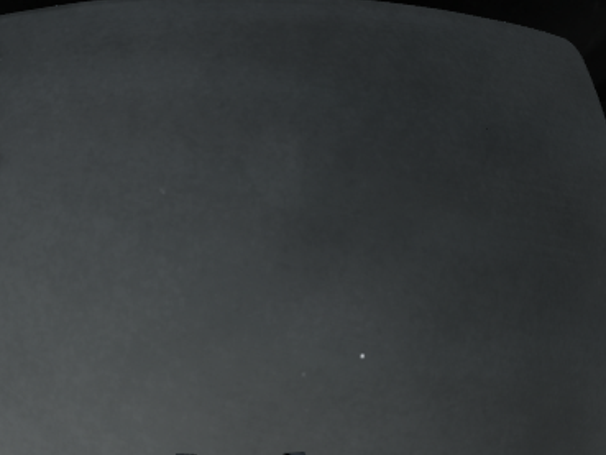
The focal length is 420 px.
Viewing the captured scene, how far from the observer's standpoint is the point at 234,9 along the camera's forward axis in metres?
0.314

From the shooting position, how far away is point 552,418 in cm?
30.1

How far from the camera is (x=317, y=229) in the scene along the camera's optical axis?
0.952 feet

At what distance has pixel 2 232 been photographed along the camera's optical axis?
0.245 meters

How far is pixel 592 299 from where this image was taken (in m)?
0.330

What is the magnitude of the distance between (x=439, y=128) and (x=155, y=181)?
8.86 inches

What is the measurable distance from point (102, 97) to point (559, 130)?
0.412 metres

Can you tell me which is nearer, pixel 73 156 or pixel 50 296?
pixel 50 296

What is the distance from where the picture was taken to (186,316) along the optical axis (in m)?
0.262

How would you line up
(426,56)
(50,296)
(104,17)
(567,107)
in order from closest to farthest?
(50,296) < (104,17) < (426,56) < (567,107)

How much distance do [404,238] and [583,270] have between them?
0.194 metres

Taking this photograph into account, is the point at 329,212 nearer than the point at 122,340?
No

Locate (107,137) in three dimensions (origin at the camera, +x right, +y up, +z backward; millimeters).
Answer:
(-139, 65, -274)

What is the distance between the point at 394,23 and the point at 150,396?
357 millimetres

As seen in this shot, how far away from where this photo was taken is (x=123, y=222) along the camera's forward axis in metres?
0.265

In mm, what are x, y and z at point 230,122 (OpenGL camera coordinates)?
(-51, 76, -293)

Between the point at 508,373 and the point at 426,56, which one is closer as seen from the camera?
the point at 508,373

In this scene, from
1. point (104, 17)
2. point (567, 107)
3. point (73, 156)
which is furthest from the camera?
point (567, 107)

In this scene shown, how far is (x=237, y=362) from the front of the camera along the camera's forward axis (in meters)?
0.263

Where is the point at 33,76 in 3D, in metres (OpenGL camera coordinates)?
(-0.211, 0.122, -0.271)

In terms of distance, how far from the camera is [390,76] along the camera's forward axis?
32.7 centimetres

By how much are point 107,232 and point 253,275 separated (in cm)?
10.3

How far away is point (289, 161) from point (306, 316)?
0.108m
